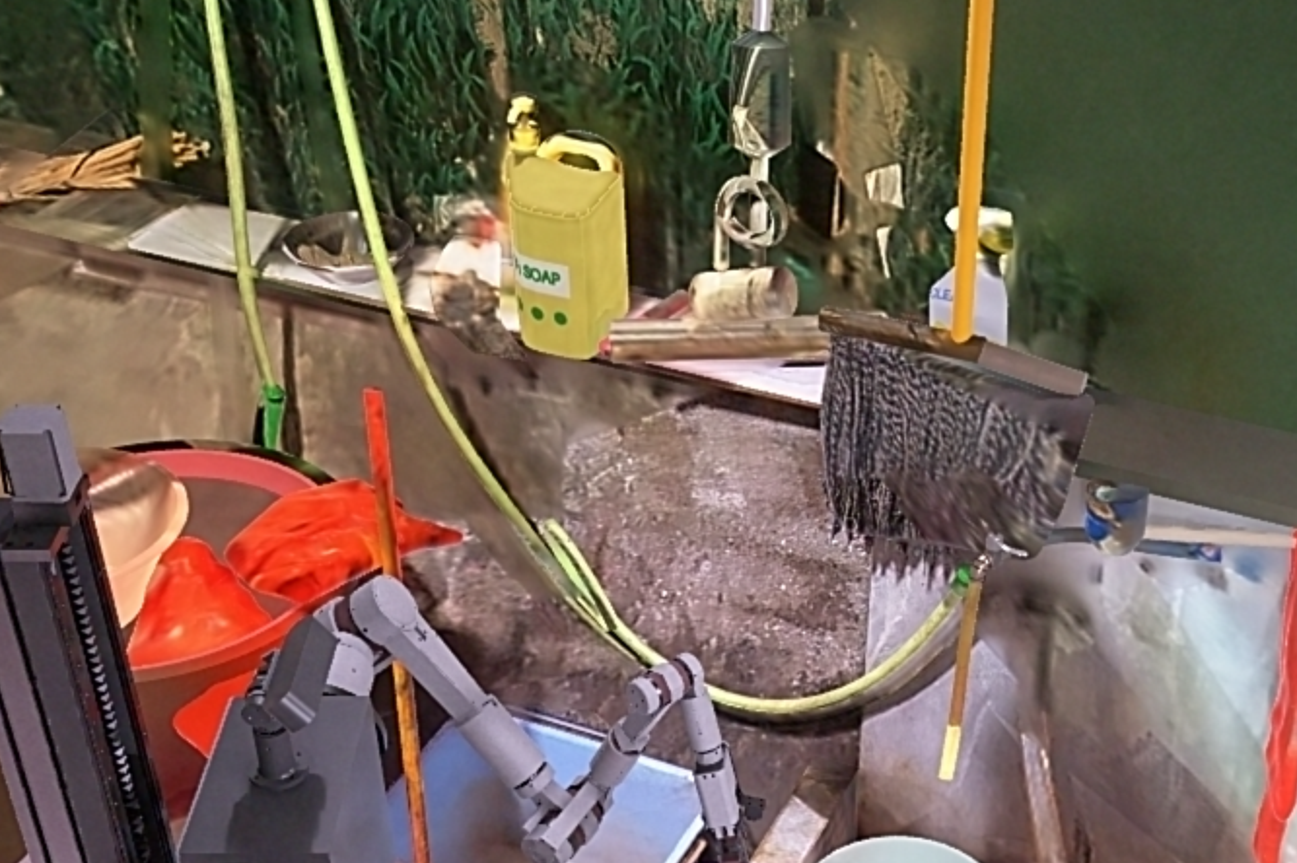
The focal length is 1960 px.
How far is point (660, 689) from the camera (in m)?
2.441
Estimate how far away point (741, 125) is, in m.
2.588
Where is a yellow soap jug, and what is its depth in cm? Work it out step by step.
Location: (564, 251)
Edge pixels: (562, 132), (572, 357)
Apparent span = √((572 − 562)² + (357 − 132)²) = 225 px
True span ≈ 31.4 cm
Distance from the camera = focal length × true span / apparent span = 1960 × 31.4 / 225 = 273.5 cm
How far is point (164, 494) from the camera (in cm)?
278.2
